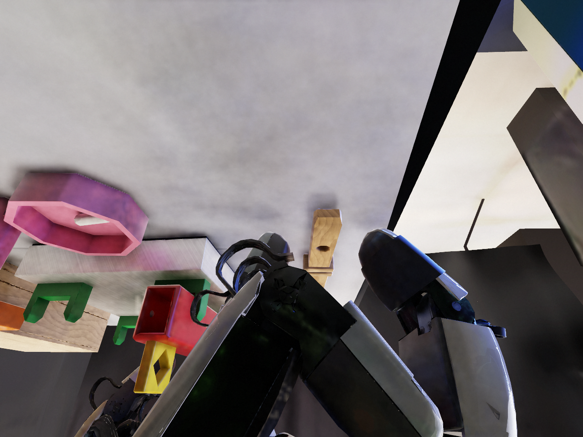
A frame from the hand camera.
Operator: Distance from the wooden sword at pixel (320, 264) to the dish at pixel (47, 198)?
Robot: 0.15 meters
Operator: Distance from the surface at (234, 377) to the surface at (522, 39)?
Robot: 0.72 meters
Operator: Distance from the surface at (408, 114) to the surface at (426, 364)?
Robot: 0.10 meters
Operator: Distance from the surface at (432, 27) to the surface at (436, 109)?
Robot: 0.03 meters
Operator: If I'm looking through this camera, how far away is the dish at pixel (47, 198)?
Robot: 0.13 meters
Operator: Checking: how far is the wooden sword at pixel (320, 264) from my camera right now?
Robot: 0.19 meters
